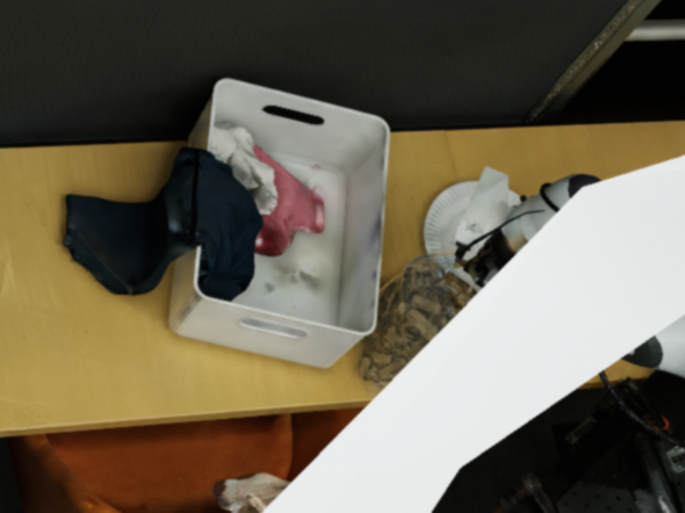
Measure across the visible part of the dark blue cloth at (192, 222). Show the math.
True size ≈ 29.6 cm
Edges: (66, 215), (262, 227)
Size in the image = sqrt((262 - 66)^2 + (227 - 215)^2) = 196 px
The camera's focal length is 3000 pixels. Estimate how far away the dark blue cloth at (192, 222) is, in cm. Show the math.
Distance from the camera = focal length * true size / size in the image = 3000 * 29.6 / 196 = 453.1 cm
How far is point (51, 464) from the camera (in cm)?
441.1
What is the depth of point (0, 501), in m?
5.110
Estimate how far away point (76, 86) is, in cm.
452.8
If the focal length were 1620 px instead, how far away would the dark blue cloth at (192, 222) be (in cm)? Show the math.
Distance from the camera = focal length * true size / size in the image = 1620 * 29.6 / 196 = 244.7 cm
